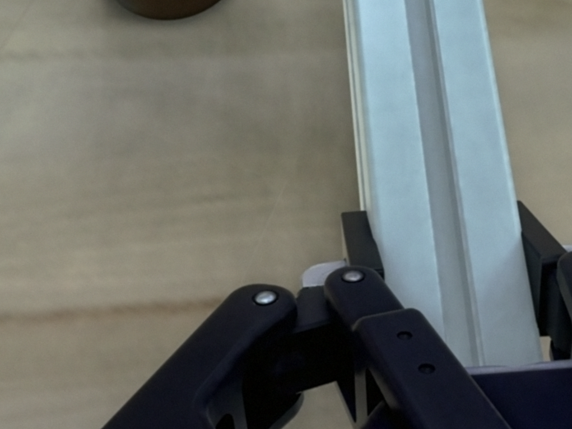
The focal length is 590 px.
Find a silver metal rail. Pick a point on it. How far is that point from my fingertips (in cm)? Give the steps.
Where the fingertips would meet: pixel (430, 235), depth ≈ 17.2 cm
Silver metal rail: pixel (399, 71), depth ≈ 16.0 cm
Forward = object depth - fingertip depth = 16.0 - 17.2 = -1.2 cm
Right of the fingertips ≈ -1.0 cm
Down from the fingertips ≈ -4.4 cm
Straight-line distance = √(forward² + right² + down²) = √((-1.2)² + (-1.0)² + (-4.4)²) = 4.7 cm
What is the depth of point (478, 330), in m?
0.140
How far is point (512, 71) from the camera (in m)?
0.239
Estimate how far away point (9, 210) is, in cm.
21.8
